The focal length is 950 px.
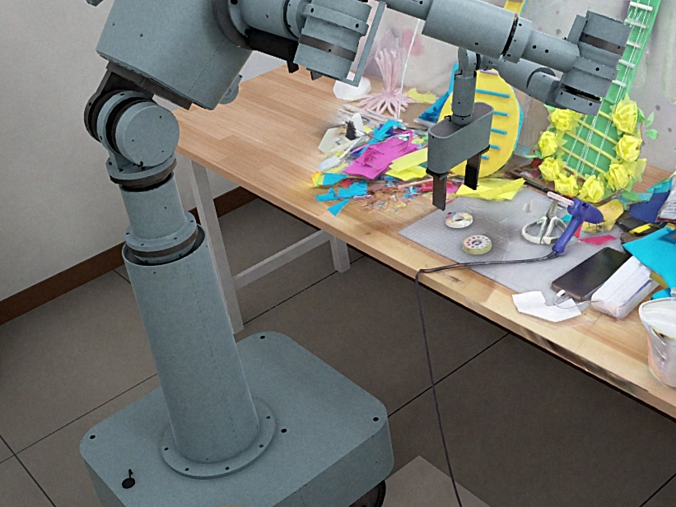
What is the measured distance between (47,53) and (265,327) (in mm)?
1110

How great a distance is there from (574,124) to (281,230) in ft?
5.568

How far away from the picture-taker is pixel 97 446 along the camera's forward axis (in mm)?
2105

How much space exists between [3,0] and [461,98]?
5.707 ft

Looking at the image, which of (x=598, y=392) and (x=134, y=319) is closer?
(x=598, y=392)

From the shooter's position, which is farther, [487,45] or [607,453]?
[607,453]

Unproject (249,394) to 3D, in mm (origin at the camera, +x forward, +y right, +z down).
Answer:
(2011, -188, 298)

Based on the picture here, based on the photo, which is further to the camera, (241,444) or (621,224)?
(241,444)

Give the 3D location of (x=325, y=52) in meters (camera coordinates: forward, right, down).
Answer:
(1.365, -0.018, -0.292)

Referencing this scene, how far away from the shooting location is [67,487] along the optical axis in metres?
2.524

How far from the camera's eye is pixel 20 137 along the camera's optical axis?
3.050 m

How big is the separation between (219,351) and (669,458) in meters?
1.169

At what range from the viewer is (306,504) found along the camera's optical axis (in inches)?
76.62

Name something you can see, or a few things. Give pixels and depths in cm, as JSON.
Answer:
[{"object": "pale pink fringed craft", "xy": [384, 49], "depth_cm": 246.2}, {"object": "green guitar", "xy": [588, 151], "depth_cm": 194.1}, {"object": "white rounded block", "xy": [639, 285], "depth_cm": 163.4}]

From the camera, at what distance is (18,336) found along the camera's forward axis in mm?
3156

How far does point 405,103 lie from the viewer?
8.066ft

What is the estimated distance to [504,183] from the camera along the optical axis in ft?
6.701

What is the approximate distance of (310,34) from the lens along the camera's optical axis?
4.490 feet
